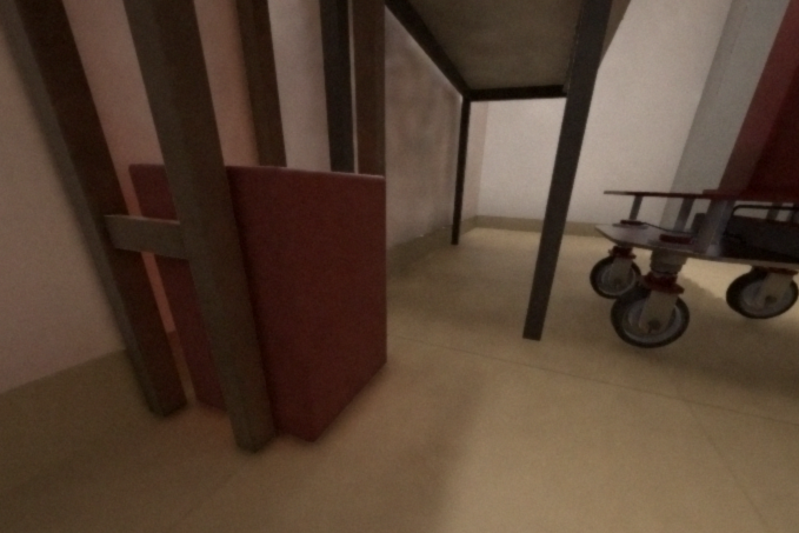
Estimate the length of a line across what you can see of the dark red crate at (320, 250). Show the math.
Actual size ≈ 32.2 cm
Edges: (305, 169), (309, 442)
Apparent size = sqrt((309 - 305)^2 + (442 - 169)^2) = 273 px
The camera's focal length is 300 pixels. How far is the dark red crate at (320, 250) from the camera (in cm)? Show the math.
Depth = focal length * actual size / apparent size = 300 * 32.2 / 273 = 35.4 cm
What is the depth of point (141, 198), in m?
0.34
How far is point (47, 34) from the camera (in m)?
0.28
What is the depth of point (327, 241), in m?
0.35
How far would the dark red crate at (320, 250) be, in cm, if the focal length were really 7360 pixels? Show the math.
Depth = focal length * actual size / apparent size = 7360 * 32.2 / 273 = 868.1 cm
